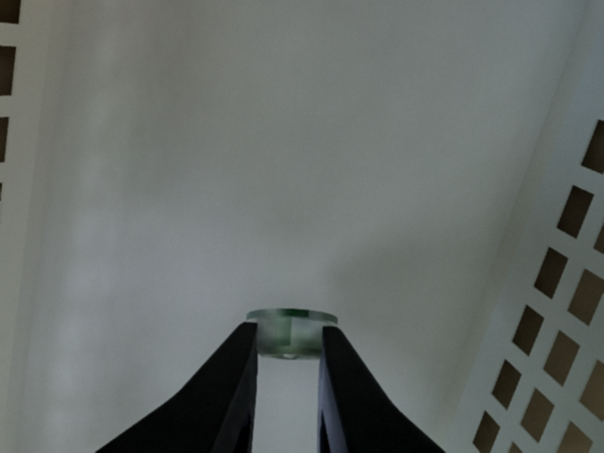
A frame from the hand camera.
[request] If you measured from the camera, would the point at x=584, y=355 or the point at x=423, y=294 be closer? Reply in plain English.
[reply] I'd say the point at x=584, y=355.
[request] Depth of the nut at x=306, y=335 from the viewer? Reply in plain English.
[reply] It's 110 millimetres away.
[request] Roughly how much farther back than the point at x=160, y=445 is the point at x=569, y=255? Reply in plain English.
[reply] It's 47 millimetres farther away.
[request] Camera distance of the point at x=406, y=25? Reply in plain English.
[reply] Roughly 120 millimetres from the viewpoint.
[request] Distance, the point at x=406, y=25 to the nut at x=306, y=335? Reply in plain English.
[reply] My estimate is 62 millimetres.
[request] what depth is the point at x=487, y=164 at
Reply in plain English.
[reply] Around 128 millimetres.
[request] Estimate how far from the lens the point at x=15, y=7 is. Reply in plain English.
[reply] I'd say 121 millimetres.
